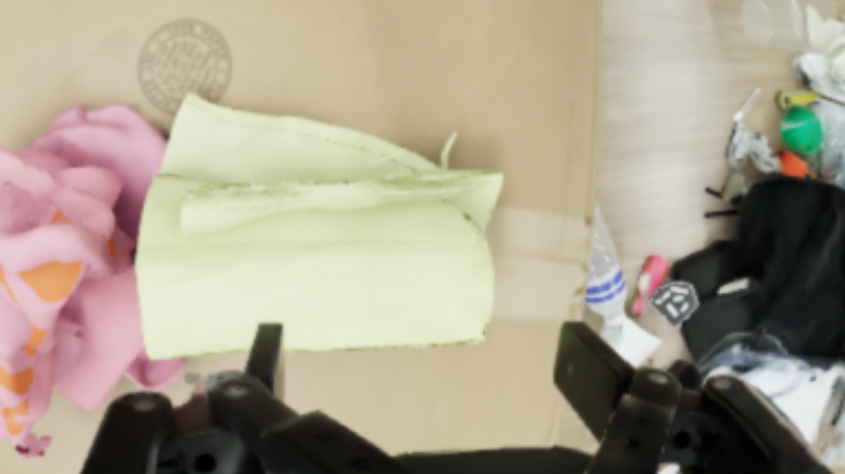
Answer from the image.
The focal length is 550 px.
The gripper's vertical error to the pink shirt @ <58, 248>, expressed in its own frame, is 16 millimetres up.
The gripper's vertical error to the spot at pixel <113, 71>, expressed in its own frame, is 96 millimetres up.
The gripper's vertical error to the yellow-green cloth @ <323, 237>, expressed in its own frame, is 15 millimetres up.
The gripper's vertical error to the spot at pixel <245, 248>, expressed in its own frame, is 12 millimetres up.
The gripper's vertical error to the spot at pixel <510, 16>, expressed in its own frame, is 124 millimetres up.
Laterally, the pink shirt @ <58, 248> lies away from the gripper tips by 148 millimetres to the left.
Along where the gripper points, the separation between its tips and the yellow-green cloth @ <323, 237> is 69 millimetres.
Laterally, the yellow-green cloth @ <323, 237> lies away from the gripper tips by 30 millimetres to the left.
